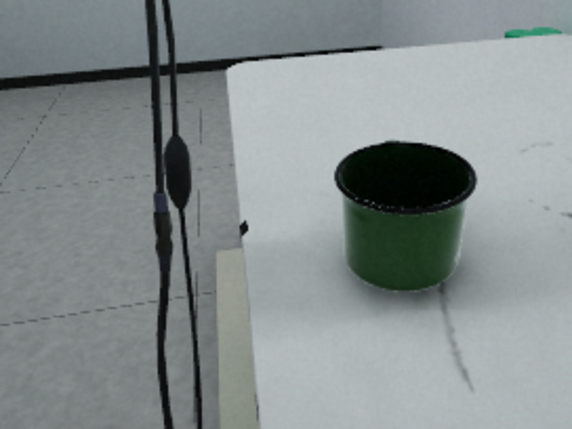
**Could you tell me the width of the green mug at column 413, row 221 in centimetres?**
8.2 centimetres.

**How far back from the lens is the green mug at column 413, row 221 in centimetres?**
32.9 centimetres.

